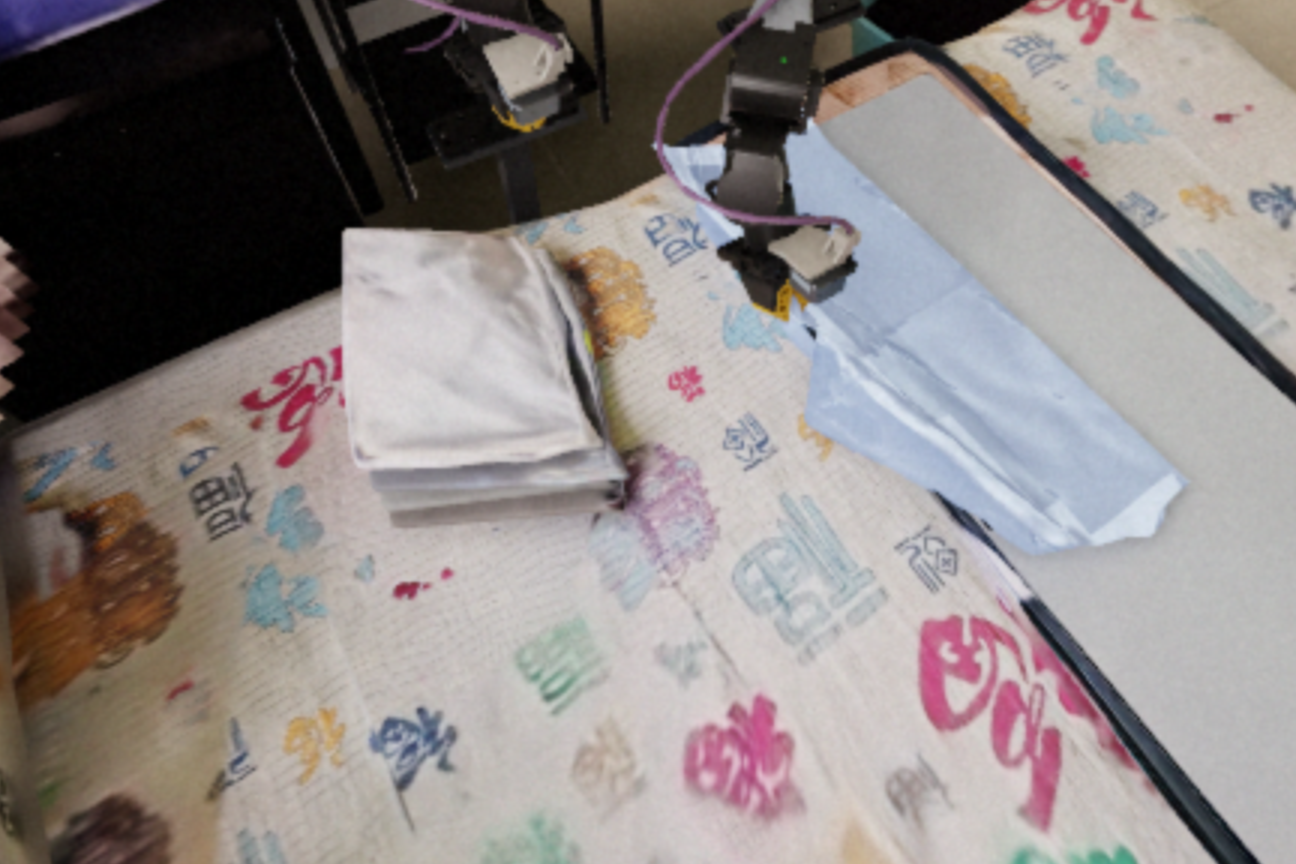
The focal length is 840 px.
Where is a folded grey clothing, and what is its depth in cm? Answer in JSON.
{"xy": [574, 505], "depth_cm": 87.7}
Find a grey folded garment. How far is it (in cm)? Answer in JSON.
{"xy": [589, 469], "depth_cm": 85.2}
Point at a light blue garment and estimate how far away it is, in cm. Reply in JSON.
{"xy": [916, 385], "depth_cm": 90.6}
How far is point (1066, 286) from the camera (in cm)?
103.2
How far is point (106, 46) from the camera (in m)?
0.81
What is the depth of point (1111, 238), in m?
1.07
